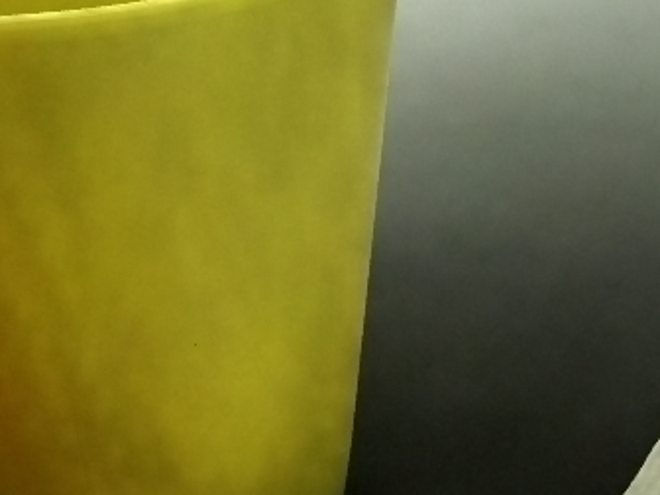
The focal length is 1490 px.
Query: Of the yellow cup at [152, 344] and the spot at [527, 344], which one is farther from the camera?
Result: It's the spot at [527, 344].
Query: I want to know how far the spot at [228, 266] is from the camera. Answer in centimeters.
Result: I'd estimate 16.3 centimetres.
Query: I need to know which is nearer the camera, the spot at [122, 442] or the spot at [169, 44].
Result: The closer one is the spot at [169, 44].
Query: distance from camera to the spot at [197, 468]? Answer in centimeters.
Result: 17.6 centimetres.
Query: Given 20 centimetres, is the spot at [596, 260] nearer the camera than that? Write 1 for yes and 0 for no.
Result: 0
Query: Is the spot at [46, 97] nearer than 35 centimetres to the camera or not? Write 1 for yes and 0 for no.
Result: 1
